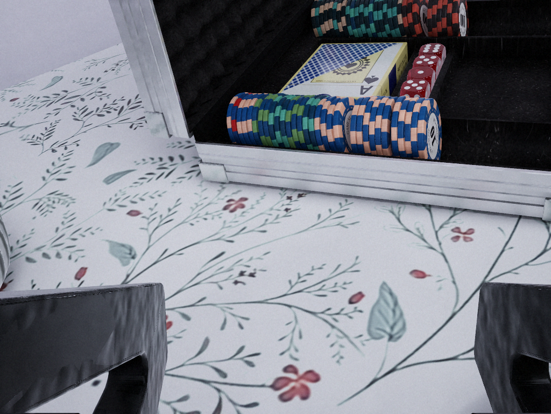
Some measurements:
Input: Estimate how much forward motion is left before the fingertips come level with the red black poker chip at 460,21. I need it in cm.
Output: 31.6
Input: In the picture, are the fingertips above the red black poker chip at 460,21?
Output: no
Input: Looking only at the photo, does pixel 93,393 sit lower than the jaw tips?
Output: yes
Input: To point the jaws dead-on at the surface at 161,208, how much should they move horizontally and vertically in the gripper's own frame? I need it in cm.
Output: left 7.6, down 4.3
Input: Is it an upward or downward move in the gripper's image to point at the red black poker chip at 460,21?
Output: up
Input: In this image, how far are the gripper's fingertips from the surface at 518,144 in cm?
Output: 23.7
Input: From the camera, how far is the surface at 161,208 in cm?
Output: 33.2
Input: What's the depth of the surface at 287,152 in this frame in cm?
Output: 30.1
